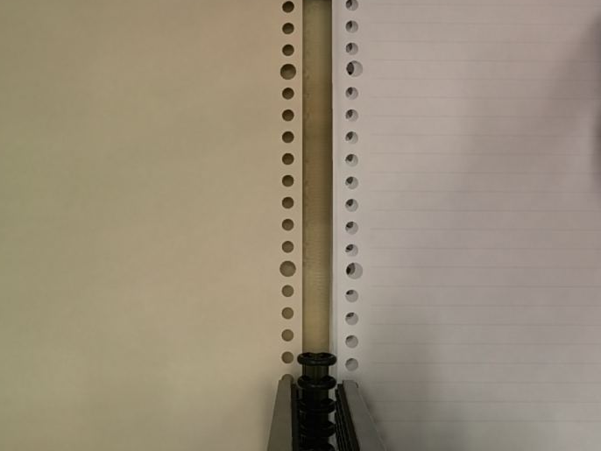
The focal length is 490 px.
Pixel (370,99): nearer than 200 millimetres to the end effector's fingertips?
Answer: yes
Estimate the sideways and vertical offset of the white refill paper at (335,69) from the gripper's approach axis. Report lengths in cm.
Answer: right: 0.9, up: 13.2
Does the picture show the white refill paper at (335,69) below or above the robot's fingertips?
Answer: above
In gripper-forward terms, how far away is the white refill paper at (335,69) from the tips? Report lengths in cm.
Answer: 4.7
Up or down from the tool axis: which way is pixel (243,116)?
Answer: up
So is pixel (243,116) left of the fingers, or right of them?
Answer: left
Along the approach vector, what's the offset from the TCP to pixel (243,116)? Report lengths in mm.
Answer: 49
